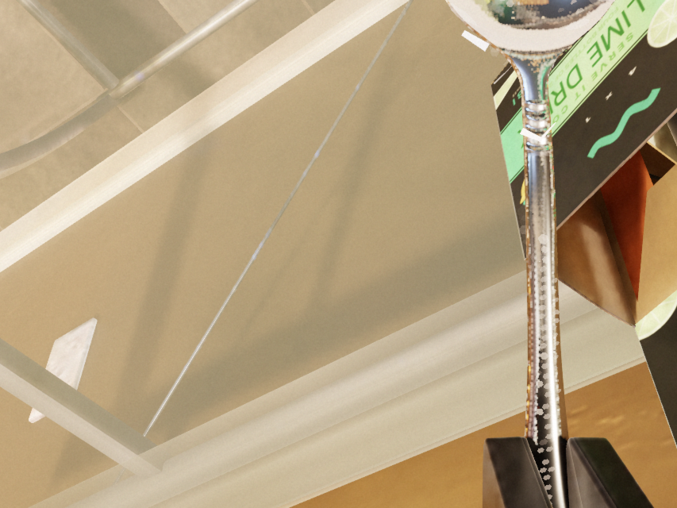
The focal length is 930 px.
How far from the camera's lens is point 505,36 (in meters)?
0.182

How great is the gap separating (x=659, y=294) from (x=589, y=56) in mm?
88

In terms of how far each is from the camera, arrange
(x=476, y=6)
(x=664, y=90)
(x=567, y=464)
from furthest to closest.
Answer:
(x=664, y=90) > (x=476, y=6) > (x=567, y=464)

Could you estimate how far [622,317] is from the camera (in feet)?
1.094

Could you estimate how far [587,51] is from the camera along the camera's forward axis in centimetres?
33.3

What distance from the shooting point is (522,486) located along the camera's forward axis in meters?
0.143

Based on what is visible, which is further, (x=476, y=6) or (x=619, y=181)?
(x=619, y=181)

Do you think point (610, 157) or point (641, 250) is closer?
point (610, 157)

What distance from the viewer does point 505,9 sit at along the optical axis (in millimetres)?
187

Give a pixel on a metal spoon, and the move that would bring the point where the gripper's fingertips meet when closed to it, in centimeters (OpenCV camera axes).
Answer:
(524, 24), offset (0.0, -8.7, 2.1)

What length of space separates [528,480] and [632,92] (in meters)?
0.187

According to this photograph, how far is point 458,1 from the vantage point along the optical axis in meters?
0.183

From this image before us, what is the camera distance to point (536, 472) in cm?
14.8

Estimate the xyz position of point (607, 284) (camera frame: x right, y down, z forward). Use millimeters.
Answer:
(100, 11, 343)

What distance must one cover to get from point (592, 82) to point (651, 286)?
7.7 cm

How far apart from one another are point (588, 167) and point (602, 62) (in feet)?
0.141

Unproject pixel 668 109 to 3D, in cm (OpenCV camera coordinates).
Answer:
(9.9, -4.3, 27.7)

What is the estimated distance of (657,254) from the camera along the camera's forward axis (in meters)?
0.340
